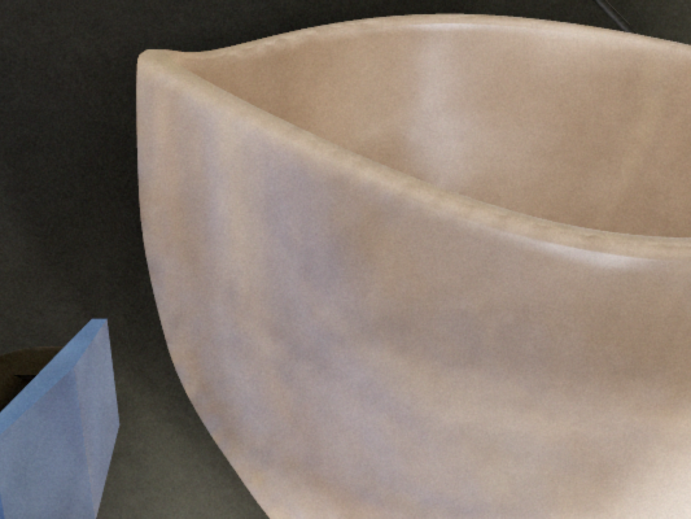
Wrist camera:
Tell me the distance between the camera and the surface at x=47, y=31. Measure in cm. Number only.
Answer:
14.4
Is the surface at x=370, y=428 nearer than 4 centimetres to the camera or not? Write 1 for yes and 0 for no.
Answer:
0
Checking: how far is the surface at x=372, y=64 from my camera right now in cm? Number only.
Answer:
14.3
Tell me how far into the scene the surface at x=453, y=441 sits, measured from the camera. Measure in cm. Number only.
Answer:
8.4
Roughly how far is the surface at x=515, y=502 from the surface at x=562, y=397 in the actual scene in cm? Number only.
Answer:
1.3
i need the depth for the surface at x=562, y=397
Measure in cm. Number only.
Answer:
7.9
Work out how far the surface at x=573, y=81 is from the camera's viewpoint. Measure in cm. Number only.
Answer:
14.2
Compute the depth of the surface at x=515, y=502 in camera coordinates. Measure in cm. Number only.
Answer:
8.6
